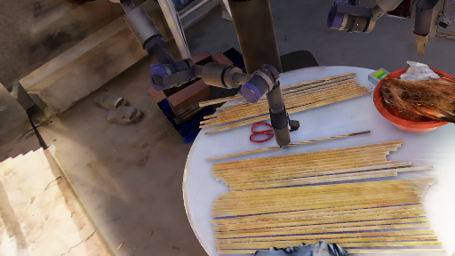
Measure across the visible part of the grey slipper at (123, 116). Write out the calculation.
Physical size ~ 12.3 cm
Edges: (123, 106), (123, 123)
Apparent size = 123 - 106 = 17 px
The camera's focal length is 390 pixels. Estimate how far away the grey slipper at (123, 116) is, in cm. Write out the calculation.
Distance = focal length * physical size / apparent size = 390 * 12.3 / 17 = 282.2 cm
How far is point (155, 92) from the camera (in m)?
2.319
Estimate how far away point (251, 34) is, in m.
1.570
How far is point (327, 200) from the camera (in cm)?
113.7
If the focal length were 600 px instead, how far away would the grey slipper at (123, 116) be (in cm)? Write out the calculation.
Distance = focal length * physical size / apparent size = 600 * 12.3 / 17 = 434.1 cm
